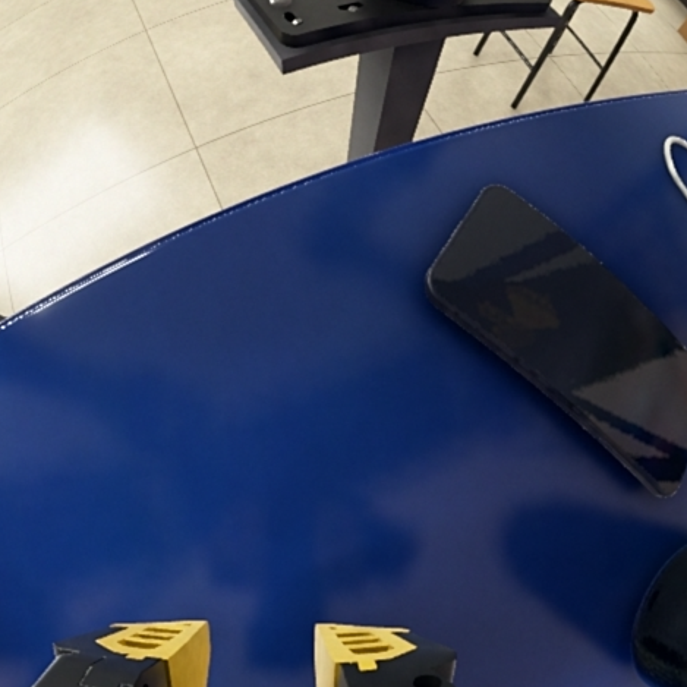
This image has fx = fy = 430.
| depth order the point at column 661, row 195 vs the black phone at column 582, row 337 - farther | The point at column 661, row 195 |
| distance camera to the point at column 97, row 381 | 163 millimetres |
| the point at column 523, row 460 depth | 172 millimetres |
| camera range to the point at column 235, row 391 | 167 millimetres |
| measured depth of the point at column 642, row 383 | 167 millimetres |
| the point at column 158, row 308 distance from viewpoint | 170 millimetres |
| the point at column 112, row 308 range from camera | 169 millimetres |
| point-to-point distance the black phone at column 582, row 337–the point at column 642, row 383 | 40 millimetres |
